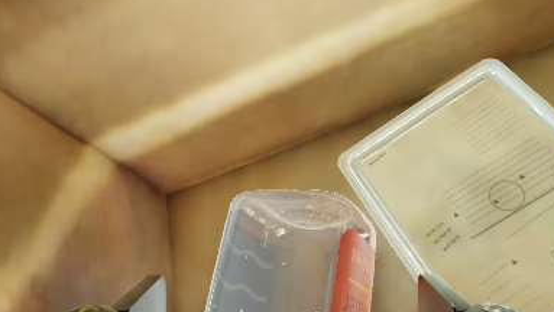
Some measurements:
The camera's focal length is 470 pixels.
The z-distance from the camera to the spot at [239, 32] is 0.21 m.
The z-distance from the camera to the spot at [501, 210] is 0.20 m.
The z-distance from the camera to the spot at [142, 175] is 0.28 m.
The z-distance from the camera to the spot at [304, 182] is 0.27 m.
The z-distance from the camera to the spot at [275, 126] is 0.27 m.
